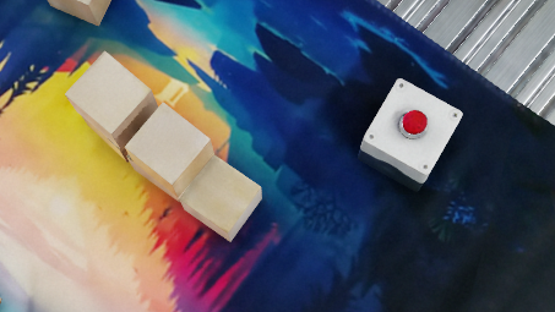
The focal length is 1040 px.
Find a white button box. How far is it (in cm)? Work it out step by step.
Pixel: (425, 135)
Edges: (376, 116), (440, 153)
Size in pixels = √((440 − 376)² + (153 − 116)²) = 74 px
Physical size ≈ 7.2 cm
Distance = focal length × physical size / size in pixels = 1040 × 7.2 / 74 = 101.2 cm
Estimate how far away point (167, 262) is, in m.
1.070
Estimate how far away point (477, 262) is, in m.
1.065
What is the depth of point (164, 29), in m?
1.114
